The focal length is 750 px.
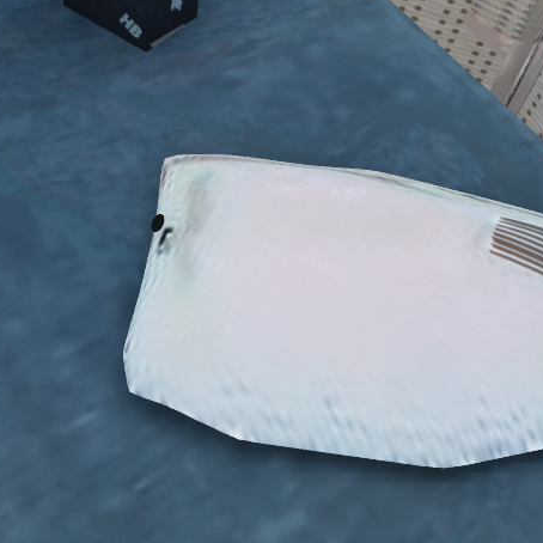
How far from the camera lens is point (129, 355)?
0.236 meters

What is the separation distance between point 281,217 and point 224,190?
0.078ft

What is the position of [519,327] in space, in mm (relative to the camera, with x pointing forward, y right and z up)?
(247, 83, -19)

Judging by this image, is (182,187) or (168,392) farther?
(182,187)

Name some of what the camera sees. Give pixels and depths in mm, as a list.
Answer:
- white plastic packet [336,358]: 234 mm

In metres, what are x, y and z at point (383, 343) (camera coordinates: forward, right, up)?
(0.237, 0.036, -0.023)

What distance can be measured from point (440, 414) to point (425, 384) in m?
0.010

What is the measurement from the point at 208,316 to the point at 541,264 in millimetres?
122

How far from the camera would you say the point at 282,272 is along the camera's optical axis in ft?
0.797

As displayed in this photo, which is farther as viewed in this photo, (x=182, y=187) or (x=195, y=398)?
(x=182, y=187)

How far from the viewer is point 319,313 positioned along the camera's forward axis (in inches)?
9.36

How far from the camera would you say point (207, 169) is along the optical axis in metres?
0.270

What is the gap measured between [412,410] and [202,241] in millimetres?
88

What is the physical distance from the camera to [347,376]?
23.3 centimetres

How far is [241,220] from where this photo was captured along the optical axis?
0.255 m

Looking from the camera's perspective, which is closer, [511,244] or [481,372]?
[481,372]

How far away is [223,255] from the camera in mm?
248

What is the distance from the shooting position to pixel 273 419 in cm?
22.9
